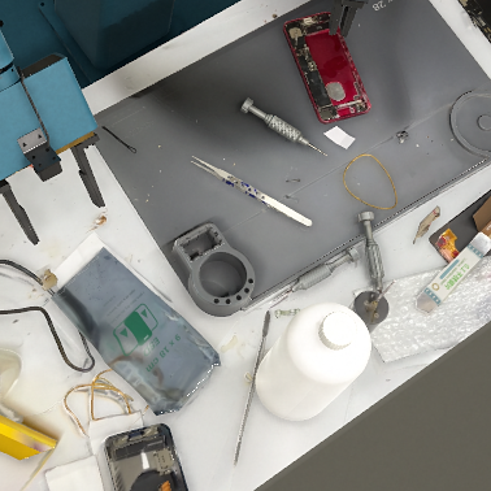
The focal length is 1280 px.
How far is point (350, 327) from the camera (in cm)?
115.8
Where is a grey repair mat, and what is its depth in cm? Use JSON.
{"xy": [456, 103], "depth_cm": 151.4}
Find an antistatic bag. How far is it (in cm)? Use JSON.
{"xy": [127, 327], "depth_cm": 137.8}
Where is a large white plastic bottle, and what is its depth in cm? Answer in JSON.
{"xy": [292, 387], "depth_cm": 124.0}
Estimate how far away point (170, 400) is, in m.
1.354
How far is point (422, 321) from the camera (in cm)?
140.6
